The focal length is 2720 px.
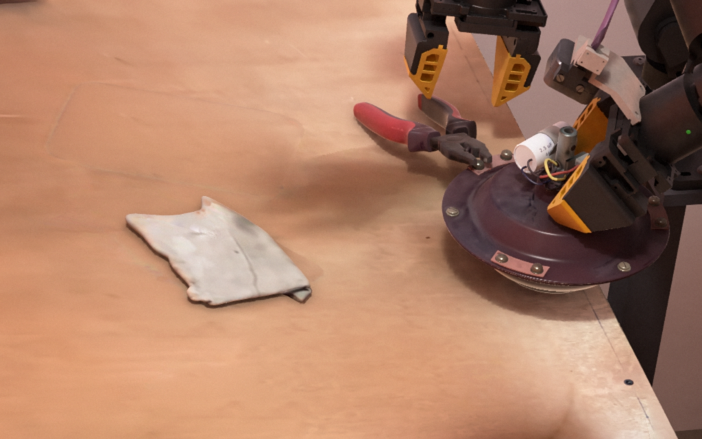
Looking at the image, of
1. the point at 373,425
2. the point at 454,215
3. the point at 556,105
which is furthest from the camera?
the point at 556,105

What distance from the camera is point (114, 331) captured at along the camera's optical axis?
2098mm

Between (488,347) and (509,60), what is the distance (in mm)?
285

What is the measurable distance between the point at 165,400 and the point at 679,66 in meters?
0.565

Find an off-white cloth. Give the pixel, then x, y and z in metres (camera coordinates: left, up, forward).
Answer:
(191, 241), at (0.128, -0.018, 2.190)

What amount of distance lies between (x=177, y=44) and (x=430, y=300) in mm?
427

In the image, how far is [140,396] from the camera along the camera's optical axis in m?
2.036

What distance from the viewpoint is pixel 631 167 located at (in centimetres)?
209.6

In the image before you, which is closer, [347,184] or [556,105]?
[347,184]

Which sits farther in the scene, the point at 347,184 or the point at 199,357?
the point at 347,184

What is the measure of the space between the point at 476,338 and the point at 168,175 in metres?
0.321

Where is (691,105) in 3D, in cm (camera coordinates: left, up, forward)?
(-26.1, 8.7, 208.9)

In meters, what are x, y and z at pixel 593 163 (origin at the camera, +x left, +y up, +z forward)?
(-0.186, 0.043, 2.092)

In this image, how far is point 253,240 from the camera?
86.62 inches

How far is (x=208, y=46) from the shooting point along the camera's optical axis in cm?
245.6

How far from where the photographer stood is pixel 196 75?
2.414m

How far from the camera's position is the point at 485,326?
2143mm

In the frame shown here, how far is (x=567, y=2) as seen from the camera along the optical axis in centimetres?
293.9
